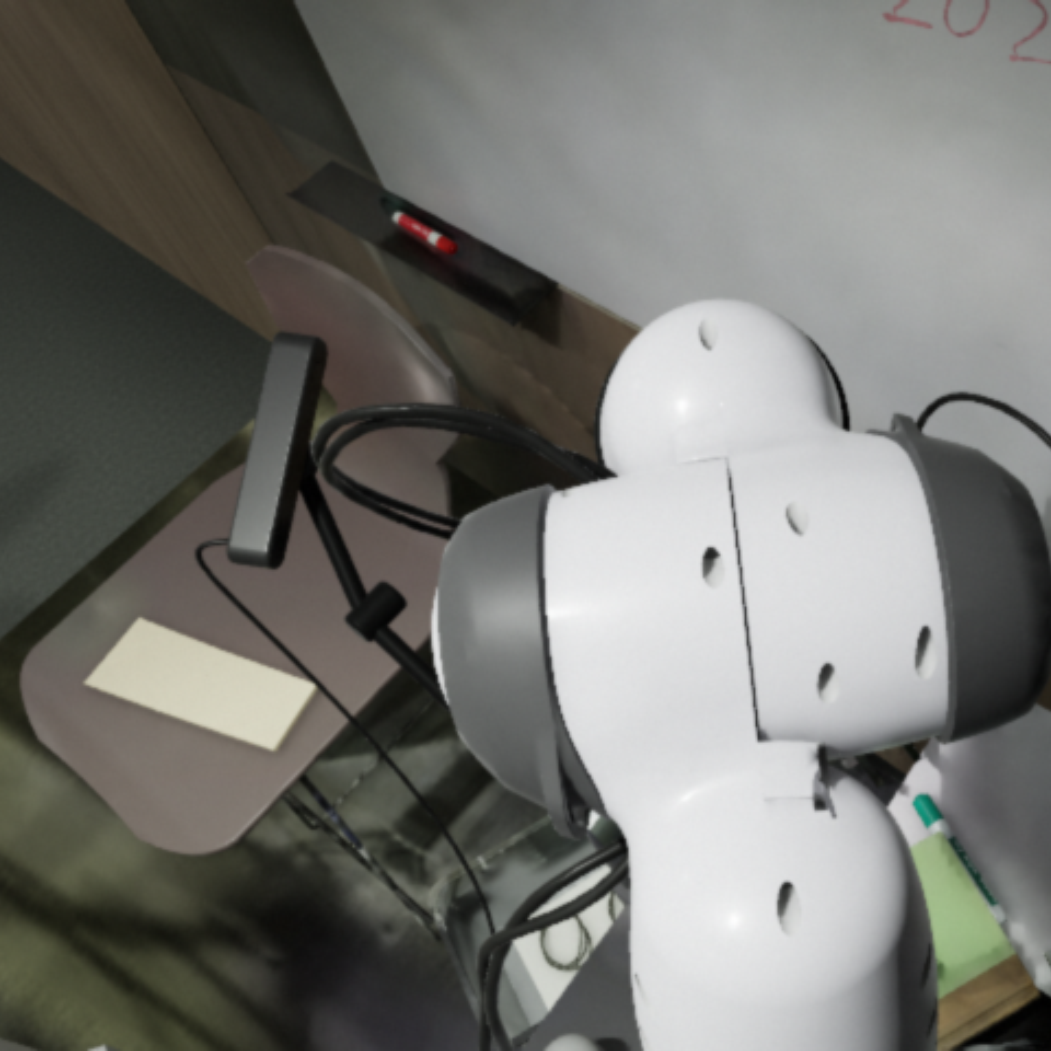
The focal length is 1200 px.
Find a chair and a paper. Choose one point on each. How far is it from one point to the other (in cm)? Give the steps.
Chair: at (93, 732), depth ≈ 136.9 cm
Paper: at (171, 677), depth ≈ 138.4 cm
Difference across the image ≈ 10.3 cm
Depth difference = 138.4 − 136.9 = 1.5 cm
Distance = √(difference across the image² + depth difference²) = √(10.3² + 1.5²) = 10.4 cm
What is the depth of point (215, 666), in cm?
138.4
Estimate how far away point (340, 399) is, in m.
1.48
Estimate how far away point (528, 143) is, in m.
1.28
